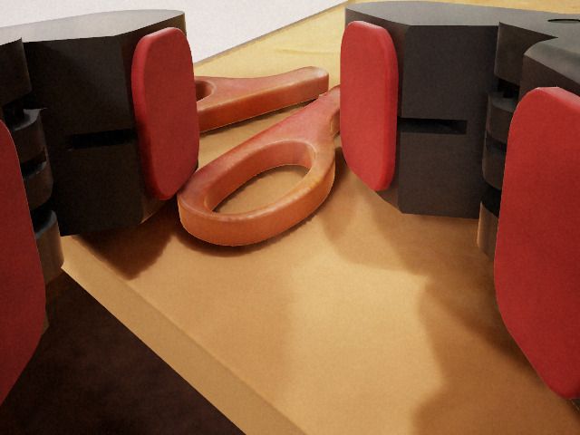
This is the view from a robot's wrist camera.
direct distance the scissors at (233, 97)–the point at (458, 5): 0.069 m.
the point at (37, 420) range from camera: 1.216 m.
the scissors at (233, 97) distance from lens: 0.184 m.
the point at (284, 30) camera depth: 0.249 m.
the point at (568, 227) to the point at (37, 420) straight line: 1.316 m.
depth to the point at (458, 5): 0.145 m.
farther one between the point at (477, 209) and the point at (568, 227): The point at (477, 209).
